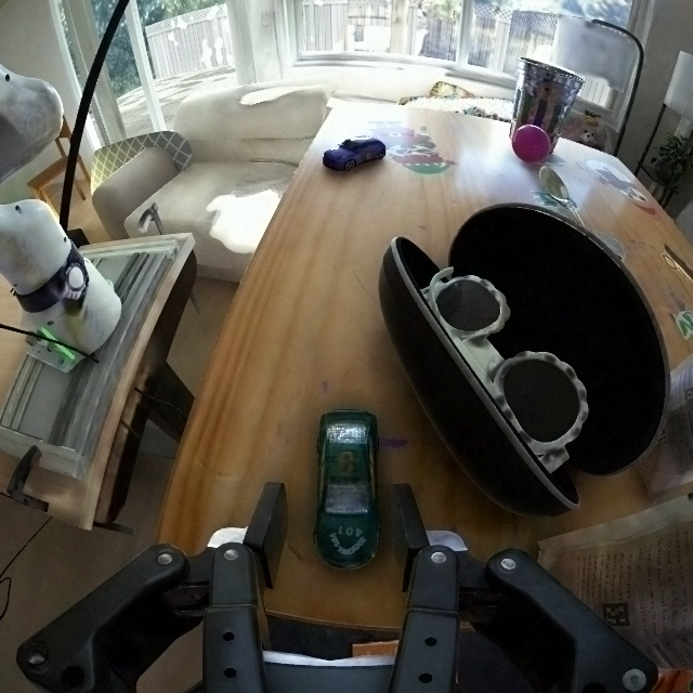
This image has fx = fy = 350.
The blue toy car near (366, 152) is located 31 cm from the end effector's fingertips.
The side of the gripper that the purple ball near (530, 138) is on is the right.
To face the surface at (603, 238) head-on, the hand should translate 25 cm to the right and 14 cm up.
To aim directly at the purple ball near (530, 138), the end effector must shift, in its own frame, up.
